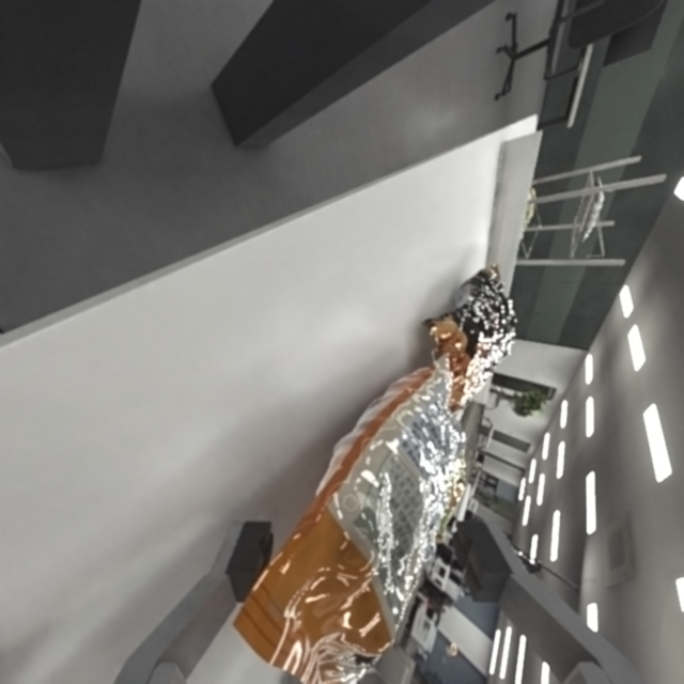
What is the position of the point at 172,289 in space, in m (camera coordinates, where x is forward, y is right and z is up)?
(0.066, -0.051, 0.016)

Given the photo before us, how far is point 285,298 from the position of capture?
9.6 centimetres

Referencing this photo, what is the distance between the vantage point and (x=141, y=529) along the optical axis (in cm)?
7.3

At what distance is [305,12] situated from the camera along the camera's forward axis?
41.3 cm

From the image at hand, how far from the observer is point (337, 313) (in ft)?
0.408

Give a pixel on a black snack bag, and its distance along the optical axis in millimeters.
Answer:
(487, 320), 239 millimeters

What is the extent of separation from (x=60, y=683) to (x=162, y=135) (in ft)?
3.015

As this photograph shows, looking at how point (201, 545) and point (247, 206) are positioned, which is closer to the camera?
point (201, 545)

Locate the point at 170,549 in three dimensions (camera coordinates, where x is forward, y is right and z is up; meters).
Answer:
(0.081, -0.064, -0.077)

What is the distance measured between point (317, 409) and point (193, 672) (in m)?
0.128

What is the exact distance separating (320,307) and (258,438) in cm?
6.9

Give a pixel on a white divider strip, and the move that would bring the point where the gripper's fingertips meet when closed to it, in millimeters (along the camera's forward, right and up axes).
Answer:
(500,234), offset (290, 269, 265)

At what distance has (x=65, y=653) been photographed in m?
0.064

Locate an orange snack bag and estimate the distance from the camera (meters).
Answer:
[386,544], 0.088 meters

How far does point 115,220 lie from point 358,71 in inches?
26.20

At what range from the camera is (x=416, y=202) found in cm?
16.7

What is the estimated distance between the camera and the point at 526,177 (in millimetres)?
325

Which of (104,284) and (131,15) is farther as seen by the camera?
(104,284)

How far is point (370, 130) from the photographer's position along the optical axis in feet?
3.772

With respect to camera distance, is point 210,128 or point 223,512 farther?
point 210,128
